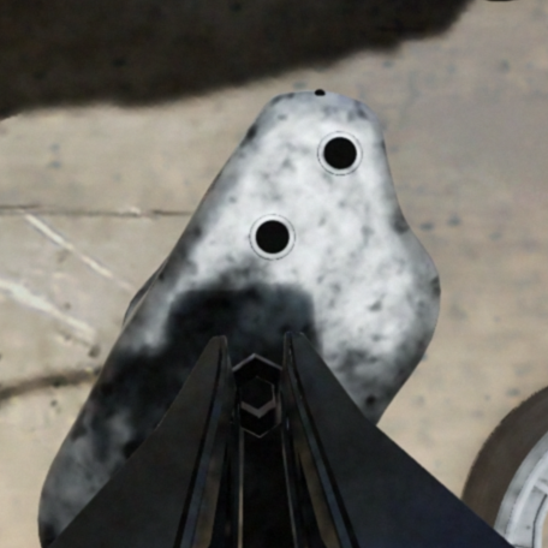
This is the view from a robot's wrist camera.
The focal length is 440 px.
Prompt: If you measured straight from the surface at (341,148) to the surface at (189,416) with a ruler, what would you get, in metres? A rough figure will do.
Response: Around 0.10 metres.

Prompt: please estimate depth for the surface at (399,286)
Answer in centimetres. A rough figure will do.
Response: 13 centimetres or so.

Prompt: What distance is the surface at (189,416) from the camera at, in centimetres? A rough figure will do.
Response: Looks like 7 centimetres.

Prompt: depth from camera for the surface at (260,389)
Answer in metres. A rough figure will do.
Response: 0.13 metres.

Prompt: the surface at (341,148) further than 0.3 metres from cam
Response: No.

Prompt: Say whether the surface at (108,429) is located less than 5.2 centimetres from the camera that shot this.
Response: No.

